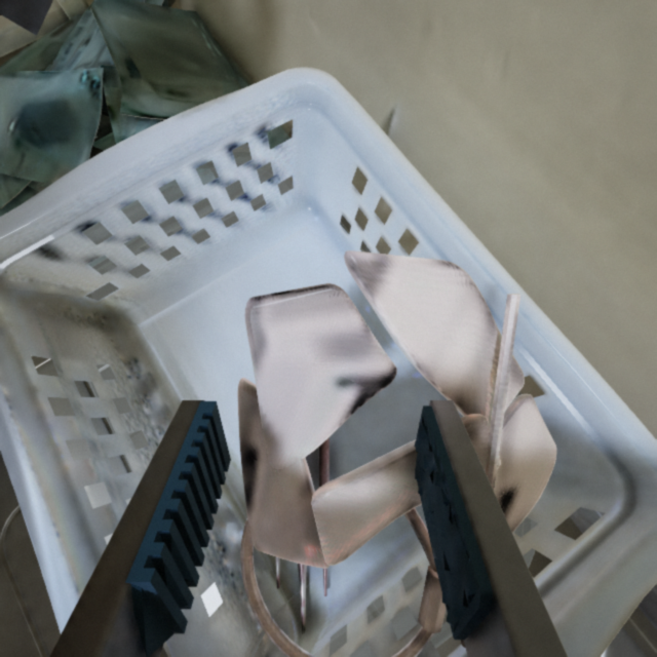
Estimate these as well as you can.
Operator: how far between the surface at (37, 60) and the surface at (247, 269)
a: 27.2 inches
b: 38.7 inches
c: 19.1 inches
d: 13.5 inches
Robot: d
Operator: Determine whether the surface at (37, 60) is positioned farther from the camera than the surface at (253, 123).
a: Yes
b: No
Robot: a
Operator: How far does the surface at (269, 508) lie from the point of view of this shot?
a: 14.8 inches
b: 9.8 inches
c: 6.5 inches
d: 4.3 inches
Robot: d
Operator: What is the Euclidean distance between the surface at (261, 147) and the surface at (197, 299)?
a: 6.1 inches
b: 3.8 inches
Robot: b
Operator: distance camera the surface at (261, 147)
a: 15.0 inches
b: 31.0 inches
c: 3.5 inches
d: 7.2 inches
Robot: d
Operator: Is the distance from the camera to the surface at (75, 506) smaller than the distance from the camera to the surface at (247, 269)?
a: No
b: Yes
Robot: b
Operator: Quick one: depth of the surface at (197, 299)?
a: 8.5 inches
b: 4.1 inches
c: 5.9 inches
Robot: a
